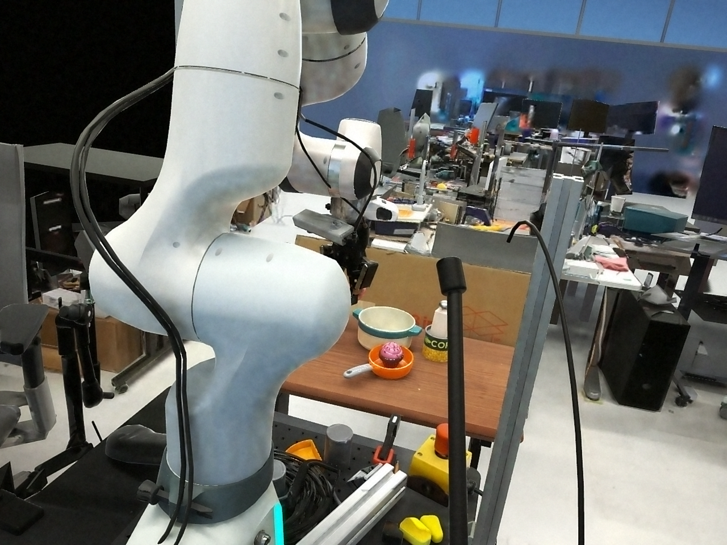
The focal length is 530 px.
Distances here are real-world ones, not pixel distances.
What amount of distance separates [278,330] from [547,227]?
297mm

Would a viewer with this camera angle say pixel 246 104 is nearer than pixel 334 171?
Yes

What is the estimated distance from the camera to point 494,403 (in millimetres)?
990

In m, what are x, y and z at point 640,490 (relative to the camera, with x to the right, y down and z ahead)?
(1.006, 0.791, 1.910)

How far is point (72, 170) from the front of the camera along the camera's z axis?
40.4 centimetres

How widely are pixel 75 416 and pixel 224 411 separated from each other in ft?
1.631

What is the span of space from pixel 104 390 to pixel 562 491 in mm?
1807

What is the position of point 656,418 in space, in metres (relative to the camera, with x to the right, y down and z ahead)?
(1.314, 0.657, 2.360)

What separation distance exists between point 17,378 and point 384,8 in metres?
2.290

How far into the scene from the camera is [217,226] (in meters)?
0.503

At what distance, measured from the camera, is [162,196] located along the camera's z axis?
455 millimetres

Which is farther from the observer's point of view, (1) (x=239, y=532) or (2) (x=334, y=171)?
(2) (x=334, y=171)

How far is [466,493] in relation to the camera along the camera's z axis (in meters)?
0.421

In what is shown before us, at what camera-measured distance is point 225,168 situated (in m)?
0.439

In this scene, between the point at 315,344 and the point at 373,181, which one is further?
the point at 373,181

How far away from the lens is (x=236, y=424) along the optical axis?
1.673 ft

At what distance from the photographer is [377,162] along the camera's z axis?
89.1 cm
